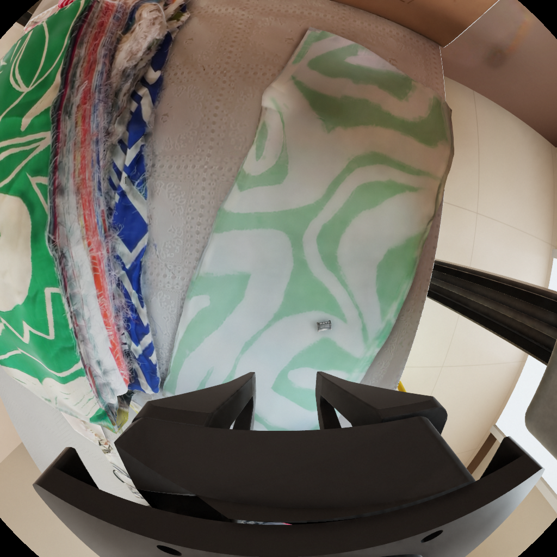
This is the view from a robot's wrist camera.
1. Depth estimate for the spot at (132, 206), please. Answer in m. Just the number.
0.242
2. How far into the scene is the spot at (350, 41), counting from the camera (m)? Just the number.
0.197
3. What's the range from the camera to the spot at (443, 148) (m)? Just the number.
0.219
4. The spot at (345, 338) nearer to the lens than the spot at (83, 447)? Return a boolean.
True
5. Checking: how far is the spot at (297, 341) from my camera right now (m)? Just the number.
0.263
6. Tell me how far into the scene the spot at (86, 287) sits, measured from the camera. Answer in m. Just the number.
0.206
